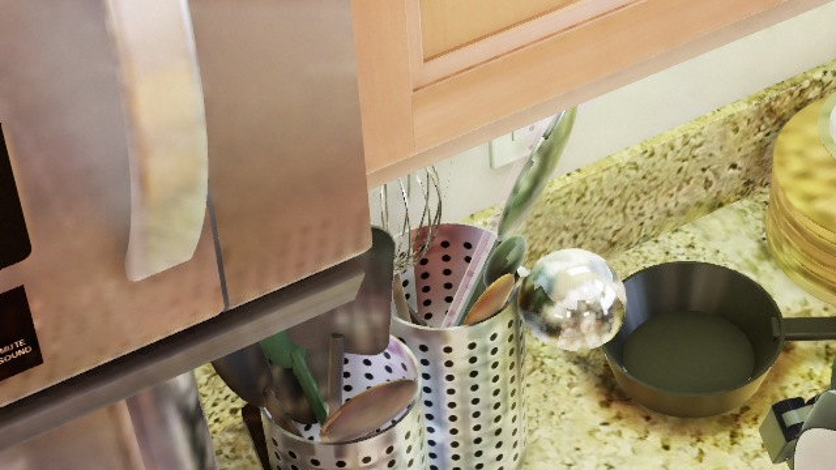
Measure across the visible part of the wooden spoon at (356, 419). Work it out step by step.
True span ≈ 7.3 cm
Opposite edges: (324, 442), (415, 381)
Span in pixels = √((415 − 324)² + (442 − 381)²) = 110 px
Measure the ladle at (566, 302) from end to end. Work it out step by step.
True span ≈ 7.0 cm
Opposite edges: (525, 323), (619, 276)
Span in pixels = √((619 − 525)² + (323 − 276)²) = 105 px
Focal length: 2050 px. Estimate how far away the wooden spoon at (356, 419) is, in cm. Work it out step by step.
Distance = focal length × true span / span in pixels = 2050 × 7.3 / 110 = 136.0 cm
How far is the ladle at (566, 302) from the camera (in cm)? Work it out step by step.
Distance = focal length × true span / span in pixels = 2050 × 7.0 / 105 = 136.7 cm
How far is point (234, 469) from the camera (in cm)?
156.0
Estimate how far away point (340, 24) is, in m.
0.846
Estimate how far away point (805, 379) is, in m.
1.597
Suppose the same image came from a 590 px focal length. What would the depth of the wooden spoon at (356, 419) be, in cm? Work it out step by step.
Distance = focal length × true span / span in pixels = 590 × 7.3 / 110 = 39.2 cm
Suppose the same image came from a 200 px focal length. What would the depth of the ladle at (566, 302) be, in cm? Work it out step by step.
Distance = focal length × true span / span in pixels = 200 × 7.0 / 105 = 13.3 cm
